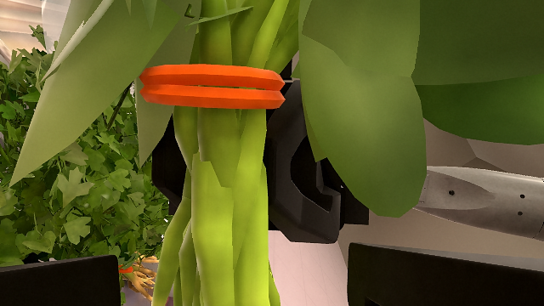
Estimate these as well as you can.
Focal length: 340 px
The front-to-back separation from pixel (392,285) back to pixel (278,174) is 2.4 cm.
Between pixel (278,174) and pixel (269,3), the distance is 3.6 cm.
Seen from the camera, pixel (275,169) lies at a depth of 7.5 cm.
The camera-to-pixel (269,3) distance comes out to 6.7 cm.
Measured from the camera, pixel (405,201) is 5.8 cm away.
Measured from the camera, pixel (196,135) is 7.1 cm away.
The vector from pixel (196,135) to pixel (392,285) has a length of 4.6 cm.
